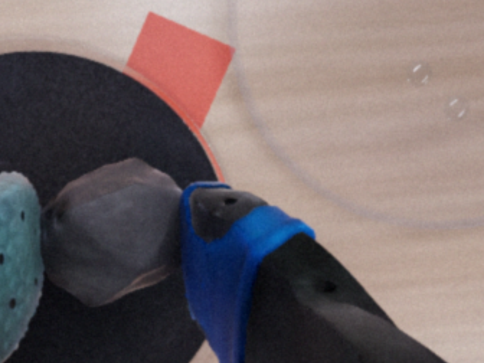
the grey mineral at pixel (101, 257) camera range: 11.0 centimeters.
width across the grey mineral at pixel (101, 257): 2.5 centimeters.
